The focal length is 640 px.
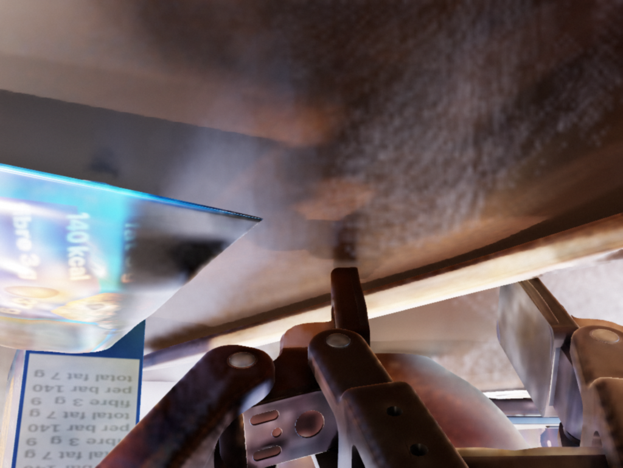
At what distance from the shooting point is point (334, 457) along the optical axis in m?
0.127

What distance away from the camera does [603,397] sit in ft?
0.334

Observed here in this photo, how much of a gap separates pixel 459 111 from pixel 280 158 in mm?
30

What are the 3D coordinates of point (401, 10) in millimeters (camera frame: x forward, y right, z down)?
(71, 10, -25)

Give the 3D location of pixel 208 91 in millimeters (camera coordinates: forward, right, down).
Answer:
(86, -14, -19)

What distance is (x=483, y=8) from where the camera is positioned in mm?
71

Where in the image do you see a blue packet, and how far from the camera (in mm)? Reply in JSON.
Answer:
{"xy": [72, 234], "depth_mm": 98}

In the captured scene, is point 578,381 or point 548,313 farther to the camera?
point 548,313

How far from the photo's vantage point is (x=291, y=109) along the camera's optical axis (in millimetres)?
91

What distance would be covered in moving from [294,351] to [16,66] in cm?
7.6

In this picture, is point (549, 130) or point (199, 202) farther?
point (199, 202)

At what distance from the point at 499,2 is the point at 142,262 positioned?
2.61 inches

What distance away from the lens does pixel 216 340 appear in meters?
0.240

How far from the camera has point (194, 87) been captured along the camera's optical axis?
0.280ft

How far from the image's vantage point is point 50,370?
20.5 centimetres

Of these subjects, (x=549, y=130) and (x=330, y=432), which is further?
(x=330, y=432)

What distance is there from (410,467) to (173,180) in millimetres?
63

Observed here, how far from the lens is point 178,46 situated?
7.7 centimetres
